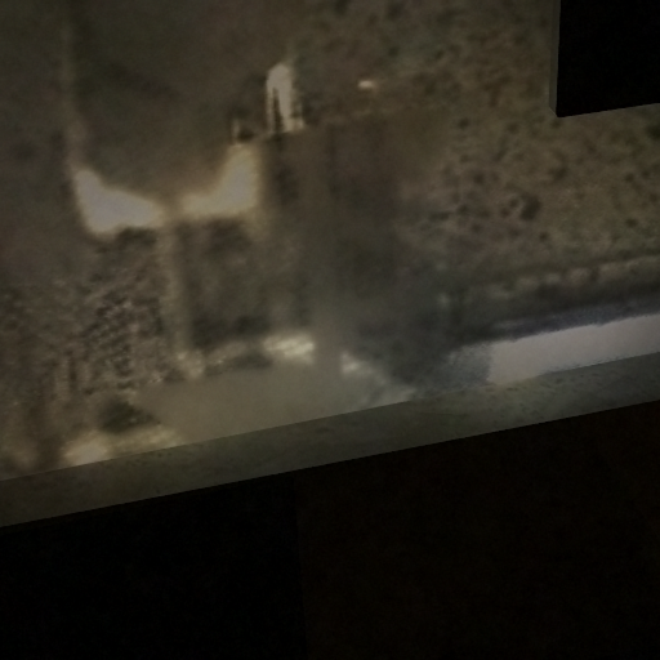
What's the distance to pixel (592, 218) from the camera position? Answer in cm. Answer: 85.5 centimeters
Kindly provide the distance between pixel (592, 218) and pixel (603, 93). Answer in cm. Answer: 7.2 centimeters
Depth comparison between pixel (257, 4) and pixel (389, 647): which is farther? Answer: pixel (389, 647)
